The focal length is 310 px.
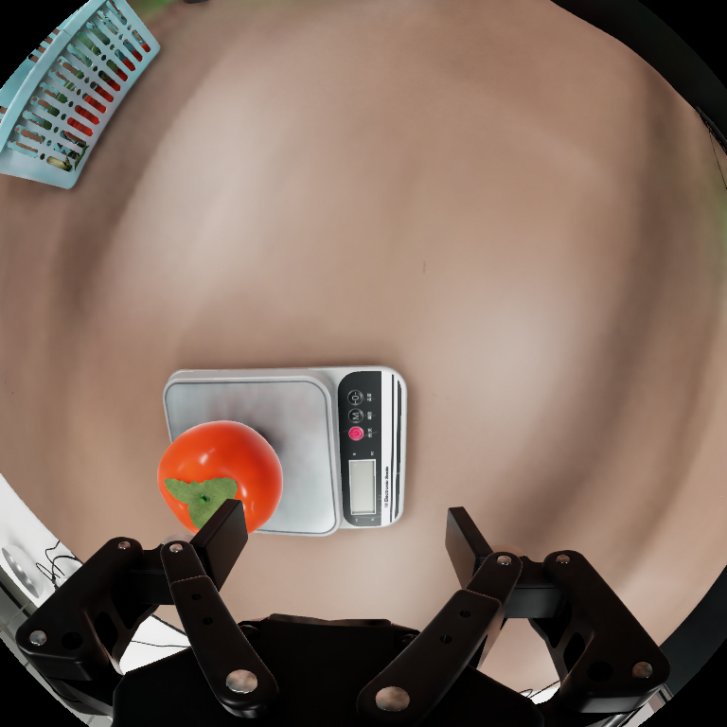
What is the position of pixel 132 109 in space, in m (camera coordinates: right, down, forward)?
(-0.281, -0.309, 0.216)

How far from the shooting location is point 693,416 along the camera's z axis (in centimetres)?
25.5

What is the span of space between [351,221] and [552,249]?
181 mm

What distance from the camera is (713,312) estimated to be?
0.767 ft

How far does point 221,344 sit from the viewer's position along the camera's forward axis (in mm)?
255

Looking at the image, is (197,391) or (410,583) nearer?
(197,391)

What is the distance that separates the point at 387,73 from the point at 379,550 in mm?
479

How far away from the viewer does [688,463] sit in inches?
10.43

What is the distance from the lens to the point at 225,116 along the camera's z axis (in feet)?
0.730

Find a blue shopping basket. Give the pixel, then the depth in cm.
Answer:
(67, 178), 20.9 cm

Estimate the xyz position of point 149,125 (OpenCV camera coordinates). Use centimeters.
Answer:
(-24.2, -26.8, 22.1)

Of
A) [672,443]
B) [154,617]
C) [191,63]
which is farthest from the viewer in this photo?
[154,617]

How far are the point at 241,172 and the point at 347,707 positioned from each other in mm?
326

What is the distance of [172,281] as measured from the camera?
0.812 ft

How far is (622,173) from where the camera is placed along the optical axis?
21.7 cm

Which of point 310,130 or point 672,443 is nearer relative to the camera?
point 310,130

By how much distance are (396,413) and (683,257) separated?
0.410 m

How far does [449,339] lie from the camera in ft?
0.820
